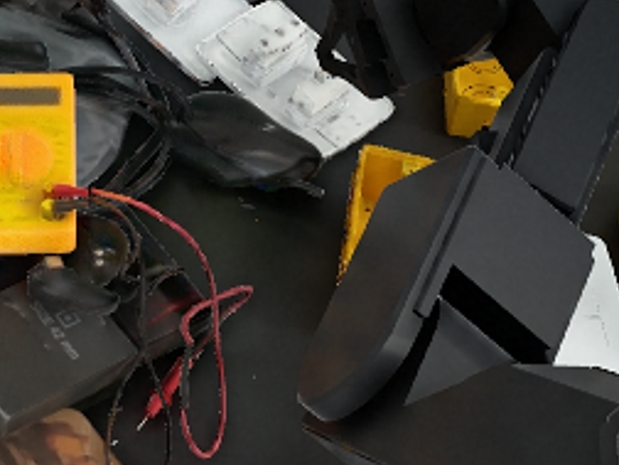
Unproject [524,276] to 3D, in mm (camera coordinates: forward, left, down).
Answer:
(1485, -113, 23)

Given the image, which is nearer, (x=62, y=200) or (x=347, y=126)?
(x=62, y=200)

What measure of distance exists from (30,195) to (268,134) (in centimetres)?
20.7

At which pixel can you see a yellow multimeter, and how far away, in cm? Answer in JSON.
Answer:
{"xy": [18, 121], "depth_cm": 169.2}

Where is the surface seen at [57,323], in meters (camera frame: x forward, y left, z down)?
(1.666, 0.149, 0.054)

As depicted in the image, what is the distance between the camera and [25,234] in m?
1.644

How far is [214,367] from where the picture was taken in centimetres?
171.8

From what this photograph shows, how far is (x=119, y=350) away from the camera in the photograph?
1.663 meters

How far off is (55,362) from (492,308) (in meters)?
0.303

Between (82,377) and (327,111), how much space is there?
0.311 m

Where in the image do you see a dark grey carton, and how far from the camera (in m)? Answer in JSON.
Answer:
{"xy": [20, 357], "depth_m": 1.645}

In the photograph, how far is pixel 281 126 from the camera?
1.819 meters

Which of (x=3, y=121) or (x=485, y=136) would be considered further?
(x=3, y=121)

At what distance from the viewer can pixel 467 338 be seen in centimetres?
144.4

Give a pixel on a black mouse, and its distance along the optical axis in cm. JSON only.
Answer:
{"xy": [246, 143], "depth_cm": 179.7}

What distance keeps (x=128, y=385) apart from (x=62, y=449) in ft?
0.241

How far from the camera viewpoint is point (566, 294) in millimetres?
1499

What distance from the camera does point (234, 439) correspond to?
66.43 inches

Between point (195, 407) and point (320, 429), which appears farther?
point (195, 407)

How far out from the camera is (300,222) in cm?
180.7
